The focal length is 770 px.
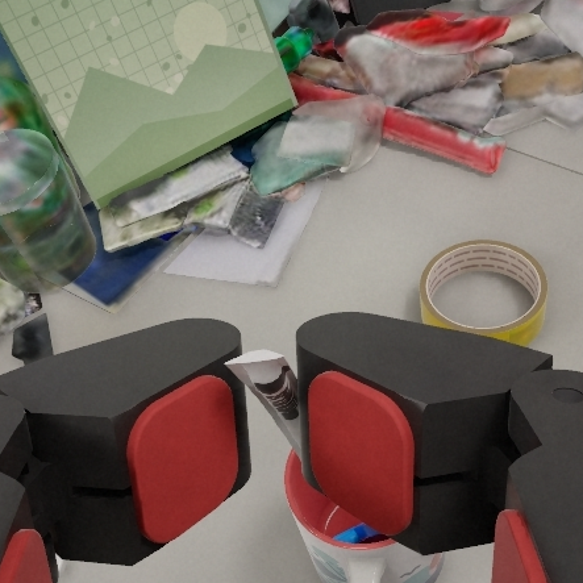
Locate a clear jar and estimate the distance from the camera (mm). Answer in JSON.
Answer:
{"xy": [7, 207], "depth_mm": 570}

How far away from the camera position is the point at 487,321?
0.556 meters

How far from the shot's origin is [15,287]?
0.651 metres

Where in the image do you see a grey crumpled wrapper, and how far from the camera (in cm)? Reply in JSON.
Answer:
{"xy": [483, 99], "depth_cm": 67.7}

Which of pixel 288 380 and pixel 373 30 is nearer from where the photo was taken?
pixel 288 380

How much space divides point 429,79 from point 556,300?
24.1 cm

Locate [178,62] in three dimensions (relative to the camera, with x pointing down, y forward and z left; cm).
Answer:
(-19.4, 65.8, 9.6)

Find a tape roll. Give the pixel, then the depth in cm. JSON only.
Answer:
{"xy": [436, 269], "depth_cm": 56.4}

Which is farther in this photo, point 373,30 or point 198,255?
point 373,30

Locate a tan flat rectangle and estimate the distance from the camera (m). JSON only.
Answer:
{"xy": [523, 82], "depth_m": 0.698}

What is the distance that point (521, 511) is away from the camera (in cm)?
12.2

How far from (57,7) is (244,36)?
156mm

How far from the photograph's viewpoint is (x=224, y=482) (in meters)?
0.180

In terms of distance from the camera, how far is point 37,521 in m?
0.155

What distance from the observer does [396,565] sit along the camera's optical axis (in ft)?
1.275

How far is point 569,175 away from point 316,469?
522 mm

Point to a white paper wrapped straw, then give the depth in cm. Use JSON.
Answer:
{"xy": [254, 371], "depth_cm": 16.4}

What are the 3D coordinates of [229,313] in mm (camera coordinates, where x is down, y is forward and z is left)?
(17, 604, 48)

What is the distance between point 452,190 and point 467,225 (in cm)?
4.3

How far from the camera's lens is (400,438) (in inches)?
6.09

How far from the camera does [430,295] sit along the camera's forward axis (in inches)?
22.54

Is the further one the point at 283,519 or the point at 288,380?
the point at 283,519
